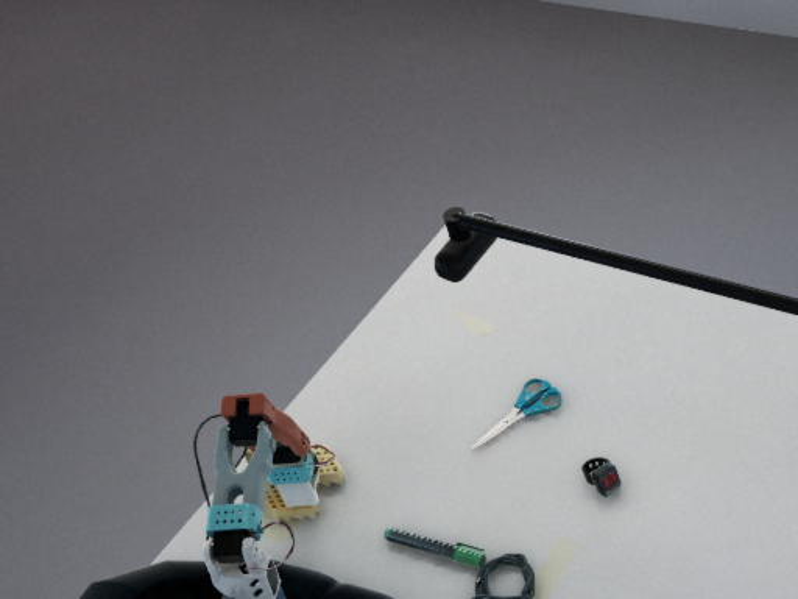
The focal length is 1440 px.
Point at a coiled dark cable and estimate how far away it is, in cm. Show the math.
Position in the image: (518, 562)
Edge pixels: (476, 576), (534, 576)
Size in the image = 534 - 476 = 58 px
Actual size ~ 6.5 cm
Depth = focal length * actual size / size in the image = 1440 * 6.5 / 58 = 161.4 cm
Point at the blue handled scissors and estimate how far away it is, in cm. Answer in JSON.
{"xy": [507, 423], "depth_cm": 175.0}
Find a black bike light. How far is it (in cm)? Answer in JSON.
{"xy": [610, 474], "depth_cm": 162.2}
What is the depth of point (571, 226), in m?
3.156
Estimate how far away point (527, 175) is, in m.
3.328
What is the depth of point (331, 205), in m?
3.443
